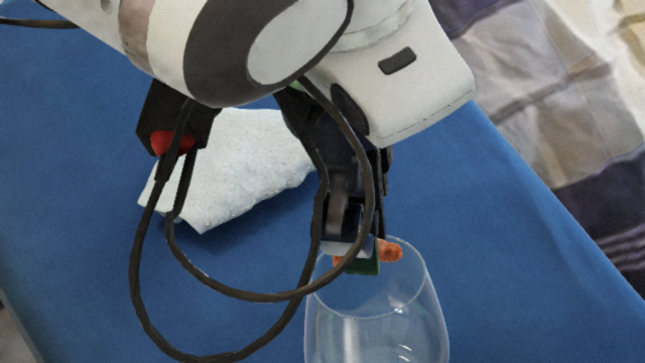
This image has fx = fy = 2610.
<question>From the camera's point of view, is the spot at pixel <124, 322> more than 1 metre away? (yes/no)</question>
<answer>yes</answer>
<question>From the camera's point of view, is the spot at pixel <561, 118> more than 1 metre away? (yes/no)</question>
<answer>yes</answer>
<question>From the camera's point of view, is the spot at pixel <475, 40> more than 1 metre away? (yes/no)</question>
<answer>yes</answer>
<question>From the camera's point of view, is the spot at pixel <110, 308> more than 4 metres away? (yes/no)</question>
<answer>no</answer>
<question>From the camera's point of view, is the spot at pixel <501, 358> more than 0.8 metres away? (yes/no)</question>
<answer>yes</answer>
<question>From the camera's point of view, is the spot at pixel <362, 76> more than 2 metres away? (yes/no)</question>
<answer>no</answer>
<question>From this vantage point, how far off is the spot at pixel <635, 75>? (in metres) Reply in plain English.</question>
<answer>Somewhere near 2.12 metres.</answer>
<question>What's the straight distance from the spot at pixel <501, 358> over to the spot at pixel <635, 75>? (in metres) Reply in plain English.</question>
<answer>Around 0.52 metres.</answer>
